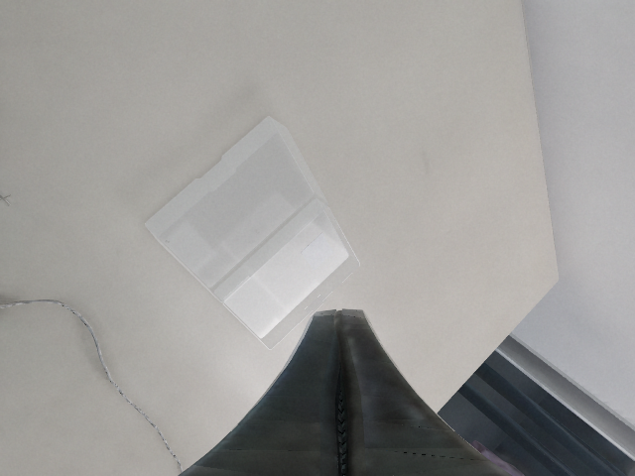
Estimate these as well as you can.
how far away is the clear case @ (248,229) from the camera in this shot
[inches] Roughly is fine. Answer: 17
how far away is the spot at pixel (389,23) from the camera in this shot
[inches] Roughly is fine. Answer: 16
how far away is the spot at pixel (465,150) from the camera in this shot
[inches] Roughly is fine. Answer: 22
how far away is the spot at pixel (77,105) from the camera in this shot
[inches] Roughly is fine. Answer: 12
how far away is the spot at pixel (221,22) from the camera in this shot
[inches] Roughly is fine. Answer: 13
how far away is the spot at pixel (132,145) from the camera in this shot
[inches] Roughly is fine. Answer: 14
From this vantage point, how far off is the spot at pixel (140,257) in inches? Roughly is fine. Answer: 15
